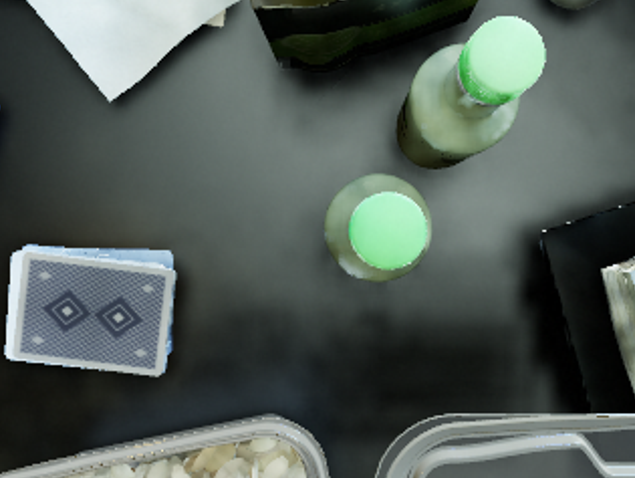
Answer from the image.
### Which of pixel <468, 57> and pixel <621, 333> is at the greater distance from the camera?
Pixel <621, 333>.

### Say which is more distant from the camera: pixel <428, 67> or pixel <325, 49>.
Pixel <325, 49>.

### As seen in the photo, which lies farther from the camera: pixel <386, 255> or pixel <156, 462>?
Pixel <156, 462>.

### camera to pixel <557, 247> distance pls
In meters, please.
0.313 m.

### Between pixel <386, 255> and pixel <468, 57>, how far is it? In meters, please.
0.069 m.

